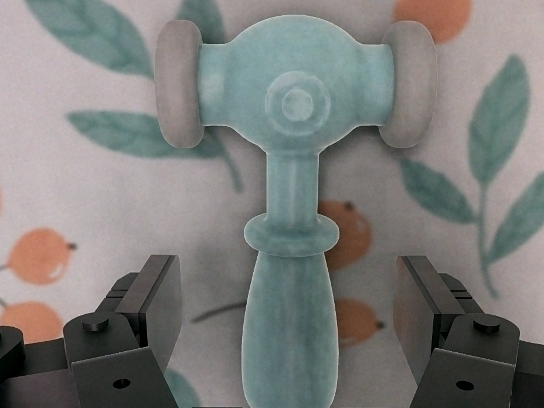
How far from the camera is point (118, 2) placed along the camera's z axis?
6.82 inches

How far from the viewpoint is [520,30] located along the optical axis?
0.17m

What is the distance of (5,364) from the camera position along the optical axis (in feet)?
0.33

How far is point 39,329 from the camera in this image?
203mm

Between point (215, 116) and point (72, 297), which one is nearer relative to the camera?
point (215, 116)

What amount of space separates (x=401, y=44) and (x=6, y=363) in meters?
0.11

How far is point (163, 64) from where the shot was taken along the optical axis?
142 mm

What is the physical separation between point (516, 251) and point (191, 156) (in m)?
0.11

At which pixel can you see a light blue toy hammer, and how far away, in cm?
[278,85], 14.1 cm

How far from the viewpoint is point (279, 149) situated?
0.15m

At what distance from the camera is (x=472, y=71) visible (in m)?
0.18

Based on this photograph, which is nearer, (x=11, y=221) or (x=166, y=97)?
(x=166, y=97)

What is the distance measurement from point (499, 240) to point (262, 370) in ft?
0.29

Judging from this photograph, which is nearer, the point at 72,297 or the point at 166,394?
the point at 166,394

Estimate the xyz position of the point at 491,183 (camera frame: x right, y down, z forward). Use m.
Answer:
(0.071, -0.007, 0.187)

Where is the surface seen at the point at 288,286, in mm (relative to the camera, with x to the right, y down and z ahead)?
(5, 23, 165)

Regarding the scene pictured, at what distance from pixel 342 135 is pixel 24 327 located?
131 millimetres

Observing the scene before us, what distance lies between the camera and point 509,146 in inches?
7.21
